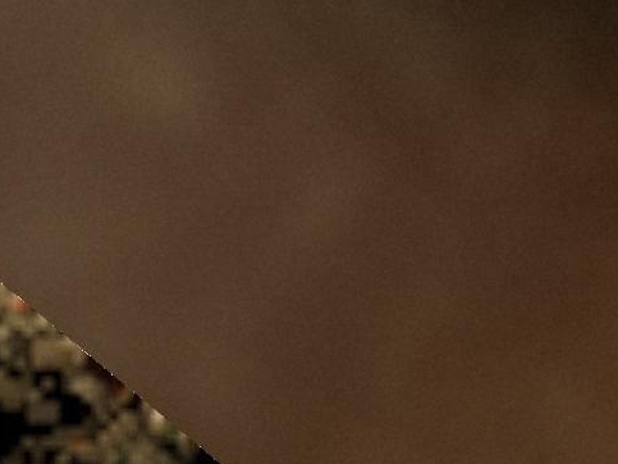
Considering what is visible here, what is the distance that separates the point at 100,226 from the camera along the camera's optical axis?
1066 millimetres

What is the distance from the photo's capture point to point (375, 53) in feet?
3.755

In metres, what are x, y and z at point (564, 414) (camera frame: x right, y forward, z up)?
(0.376, 1.357, -0.268)

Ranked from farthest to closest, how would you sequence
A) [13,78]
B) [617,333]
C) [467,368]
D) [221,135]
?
[617,333], [467,368], [221,135], [13,78]

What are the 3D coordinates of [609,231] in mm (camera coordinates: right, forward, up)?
(431, 1324, 1)

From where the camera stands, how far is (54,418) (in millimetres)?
1704

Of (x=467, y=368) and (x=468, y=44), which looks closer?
(x=468, y=44)

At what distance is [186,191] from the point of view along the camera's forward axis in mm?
1093

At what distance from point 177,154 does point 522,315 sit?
1.770 feet

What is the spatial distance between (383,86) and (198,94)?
0.763 feet

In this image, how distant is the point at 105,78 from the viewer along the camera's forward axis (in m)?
1.038

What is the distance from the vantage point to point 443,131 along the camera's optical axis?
119.8 centimetres

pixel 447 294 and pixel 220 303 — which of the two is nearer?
pixel 220 303

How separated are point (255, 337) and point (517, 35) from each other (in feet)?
1.693

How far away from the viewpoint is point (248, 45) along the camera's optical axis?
1087 mm

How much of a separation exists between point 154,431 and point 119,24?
37.77 inches

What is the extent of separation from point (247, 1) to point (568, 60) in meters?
0.453

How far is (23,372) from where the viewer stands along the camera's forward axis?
1.669m

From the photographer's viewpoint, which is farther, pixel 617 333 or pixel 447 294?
pixel 617 333

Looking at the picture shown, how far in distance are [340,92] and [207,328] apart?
327mm

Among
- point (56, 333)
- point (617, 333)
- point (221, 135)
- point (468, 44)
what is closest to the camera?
point (221, 135)

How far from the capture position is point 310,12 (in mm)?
1106

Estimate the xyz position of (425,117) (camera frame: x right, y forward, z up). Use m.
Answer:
(0.148, 1.185, 0.146)
